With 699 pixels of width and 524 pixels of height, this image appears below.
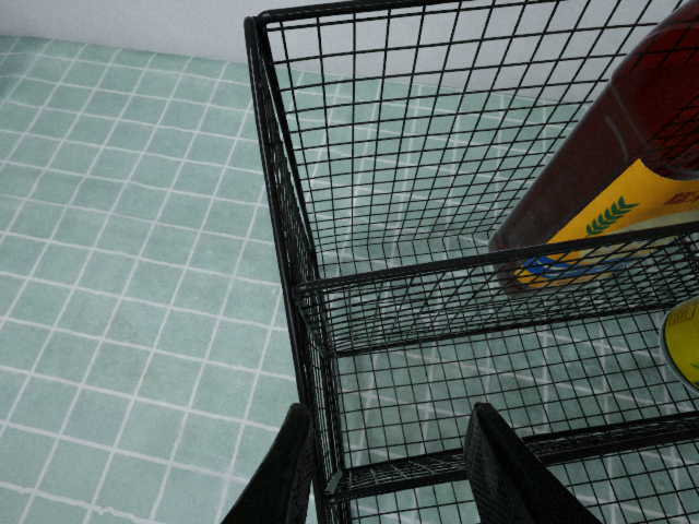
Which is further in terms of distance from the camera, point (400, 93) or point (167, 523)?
point (400, 93)

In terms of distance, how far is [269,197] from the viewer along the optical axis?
13.2 centimetres

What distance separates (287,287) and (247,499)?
0.07 meters

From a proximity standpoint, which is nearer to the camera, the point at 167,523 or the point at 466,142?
the point at 167,523

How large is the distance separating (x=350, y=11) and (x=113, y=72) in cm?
45.6

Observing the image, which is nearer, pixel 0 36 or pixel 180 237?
pixel 180 237

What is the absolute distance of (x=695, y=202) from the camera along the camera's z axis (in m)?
0.16

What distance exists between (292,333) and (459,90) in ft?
1.31

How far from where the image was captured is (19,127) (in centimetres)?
42.1

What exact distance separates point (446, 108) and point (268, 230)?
0.800 feet

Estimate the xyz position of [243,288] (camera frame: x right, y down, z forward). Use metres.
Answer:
(-0.098, 0.025, 0.342)

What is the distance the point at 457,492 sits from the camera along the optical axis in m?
0.28

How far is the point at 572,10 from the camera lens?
338mm

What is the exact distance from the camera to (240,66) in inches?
17.84

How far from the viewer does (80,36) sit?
0.47m

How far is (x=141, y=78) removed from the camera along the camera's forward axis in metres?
0.45

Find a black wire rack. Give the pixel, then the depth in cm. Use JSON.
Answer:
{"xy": [322, 493], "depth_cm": 14.6}

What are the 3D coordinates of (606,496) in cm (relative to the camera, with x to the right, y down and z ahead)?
(19.1, 17.4, 27.5)
